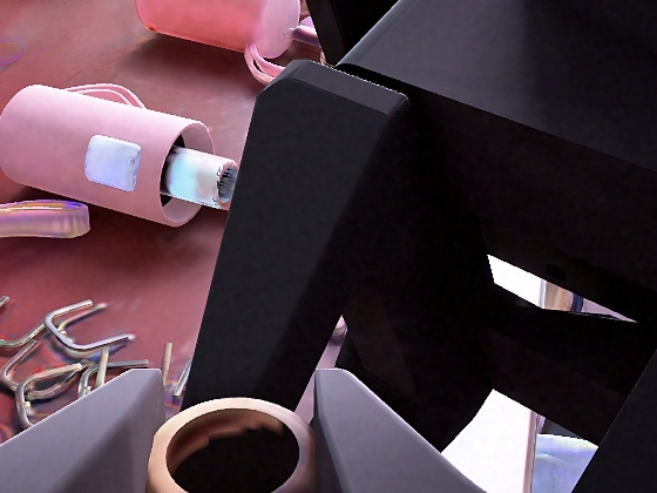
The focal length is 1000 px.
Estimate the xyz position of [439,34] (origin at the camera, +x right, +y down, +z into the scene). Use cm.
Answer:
(1.3, -2.5, 11.6)

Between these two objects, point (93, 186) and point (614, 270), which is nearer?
point (614, 270)

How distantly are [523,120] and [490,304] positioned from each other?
0.048 m

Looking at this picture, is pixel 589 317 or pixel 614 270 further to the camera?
pixel 589 317

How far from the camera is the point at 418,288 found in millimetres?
128

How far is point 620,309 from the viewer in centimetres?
16.2

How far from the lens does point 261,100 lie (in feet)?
0.389

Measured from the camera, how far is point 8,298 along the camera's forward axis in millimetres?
263

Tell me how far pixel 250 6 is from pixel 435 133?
0.873ft

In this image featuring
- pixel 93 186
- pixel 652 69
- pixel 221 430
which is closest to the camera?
pixel 221 430

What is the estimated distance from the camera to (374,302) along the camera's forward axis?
12.5cm

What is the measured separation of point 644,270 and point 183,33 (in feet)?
1.011

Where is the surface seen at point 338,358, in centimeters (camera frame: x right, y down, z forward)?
(0.2, 1.7, 15.3)

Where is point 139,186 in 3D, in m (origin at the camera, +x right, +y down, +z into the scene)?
(-0.053, -0.017, 0.275)

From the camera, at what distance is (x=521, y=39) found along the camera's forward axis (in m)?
0.114

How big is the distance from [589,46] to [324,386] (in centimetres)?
5.6

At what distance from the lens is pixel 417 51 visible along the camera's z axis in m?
0.115

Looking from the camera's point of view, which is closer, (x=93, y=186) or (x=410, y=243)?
(x=410, y=243)

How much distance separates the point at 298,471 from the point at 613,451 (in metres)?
0.029

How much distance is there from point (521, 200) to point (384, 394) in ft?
0.147

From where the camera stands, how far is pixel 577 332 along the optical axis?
5.59 inches

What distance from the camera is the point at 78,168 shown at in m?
0.283

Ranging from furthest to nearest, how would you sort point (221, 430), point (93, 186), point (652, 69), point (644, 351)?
point (93, 186), point (644, 351), point (652, 69), point (221, 430)
